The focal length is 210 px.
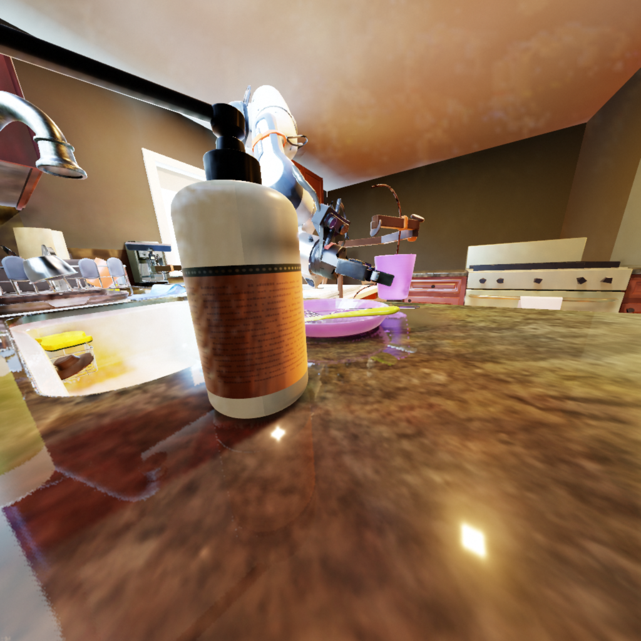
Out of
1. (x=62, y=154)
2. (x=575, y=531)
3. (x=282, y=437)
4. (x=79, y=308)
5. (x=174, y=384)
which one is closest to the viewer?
(x=575, y=531)

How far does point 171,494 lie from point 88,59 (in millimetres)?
166

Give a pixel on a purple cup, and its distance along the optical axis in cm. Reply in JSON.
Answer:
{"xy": [384, 263], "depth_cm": 38.1}

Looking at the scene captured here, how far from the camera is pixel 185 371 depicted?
18.4cm

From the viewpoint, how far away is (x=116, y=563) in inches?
2.48

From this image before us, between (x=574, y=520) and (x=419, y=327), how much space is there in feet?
0.740

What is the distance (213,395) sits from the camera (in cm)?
11.7

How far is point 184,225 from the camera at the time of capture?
9.3 cm

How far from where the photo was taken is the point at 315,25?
1280 millimetres

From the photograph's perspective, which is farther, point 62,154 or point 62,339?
point 62,339

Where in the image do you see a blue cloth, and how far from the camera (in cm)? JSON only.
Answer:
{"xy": [164, 290], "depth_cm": 86.1}

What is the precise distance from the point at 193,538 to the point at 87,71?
0.555 feet

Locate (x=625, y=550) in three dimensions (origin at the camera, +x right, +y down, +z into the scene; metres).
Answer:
(0.090, 0.068, 0.061)

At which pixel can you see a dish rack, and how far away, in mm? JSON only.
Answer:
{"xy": [46, 298], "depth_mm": 780}

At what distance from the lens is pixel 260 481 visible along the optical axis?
85 millimetres

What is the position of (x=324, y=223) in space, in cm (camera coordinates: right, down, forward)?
(0.8, -18.9, 40.1)

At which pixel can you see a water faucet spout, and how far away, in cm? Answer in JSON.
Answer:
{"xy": [49, 142], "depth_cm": 20.7}

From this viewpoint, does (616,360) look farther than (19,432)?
Yes

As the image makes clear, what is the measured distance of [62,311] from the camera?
58.0 centimetres

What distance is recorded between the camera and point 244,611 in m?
0.053

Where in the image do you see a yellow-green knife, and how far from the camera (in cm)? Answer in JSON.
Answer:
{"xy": [352, 314], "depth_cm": 26.3}

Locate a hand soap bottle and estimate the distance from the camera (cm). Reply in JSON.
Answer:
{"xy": [241, 297], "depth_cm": 9.8}

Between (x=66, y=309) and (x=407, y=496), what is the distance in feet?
3.020
